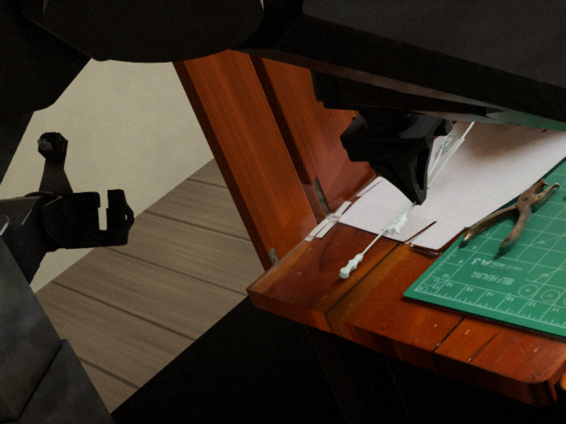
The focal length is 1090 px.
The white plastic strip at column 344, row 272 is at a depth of 47.3 inches.
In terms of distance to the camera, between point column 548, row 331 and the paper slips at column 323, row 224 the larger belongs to the paper slips at column 323, row 224.
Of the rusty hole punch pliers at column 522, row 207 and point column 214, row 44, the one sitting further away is the rusty hole punch pliers at column 522, row 207.
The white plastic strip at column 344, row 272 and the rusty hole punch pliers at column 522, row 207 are 8.1 inches apart.
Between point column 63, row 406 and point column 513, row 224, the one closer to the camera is point column 63, row 406.
